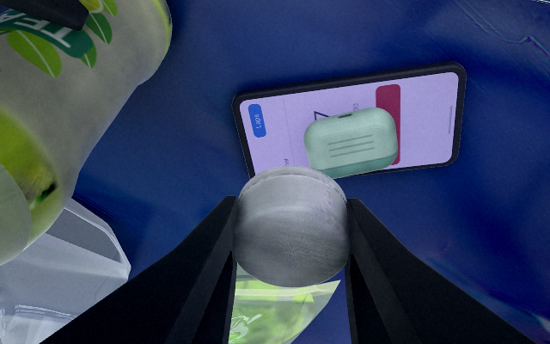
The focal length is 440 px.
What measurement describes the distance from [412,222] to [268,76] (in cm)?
17.4

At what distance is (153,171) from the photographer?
0.337m

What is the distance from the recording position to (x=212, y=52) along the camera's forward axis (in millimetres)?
278

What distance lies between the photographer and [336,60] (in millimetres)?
279

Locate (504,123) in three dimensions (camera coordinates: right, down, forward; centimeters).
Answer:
(15.9, -3.4, 30.3)

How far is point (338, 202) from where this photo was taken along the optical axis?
110mm

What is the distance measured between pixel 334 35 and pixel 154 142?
0.490ft

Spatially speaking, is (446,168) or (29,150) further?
(446,168)

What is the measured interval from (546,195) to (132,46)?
12.57 inches

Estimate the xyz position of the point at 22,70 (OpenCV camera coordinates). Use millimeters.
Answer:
(-79, -32, 136)

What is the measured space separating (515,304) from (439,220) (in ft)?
0.472

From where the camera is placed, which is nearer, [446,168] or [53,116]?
[53,116]

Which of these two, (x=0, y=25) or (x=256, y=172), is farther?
(x=256, y=172)

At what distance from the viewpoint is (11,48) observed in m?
0.142

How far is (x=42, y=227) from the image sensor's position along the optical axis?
0.449 feet

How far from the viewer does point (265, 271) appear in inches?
4.54

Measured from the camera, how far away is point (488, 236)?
368 mm
